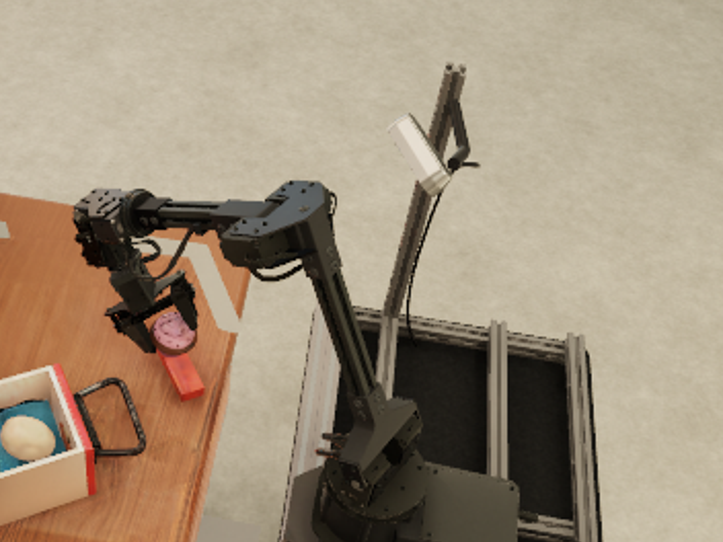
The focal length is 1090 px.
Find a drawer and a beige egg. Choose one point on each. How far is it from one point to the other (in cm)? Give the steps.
Drawer: at (29, 493), depth ≈ 109.0 cm
Beige egg: at (31, 440), depth ≈ 109.3 cm
Difference in the image plane ≈ 5.3 cm
Depth difference = 109.3 - 109.0 = 0.3 cm
Straight-line distance = sqrt(difference in the image plane^2 + depth difference^2) = sqrt(5.3^2 + 0.3^2) = 5.3 cm
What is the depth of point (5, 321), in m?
1.285
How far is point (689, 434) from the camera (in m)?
2.093
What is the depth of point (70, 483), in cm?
110.9
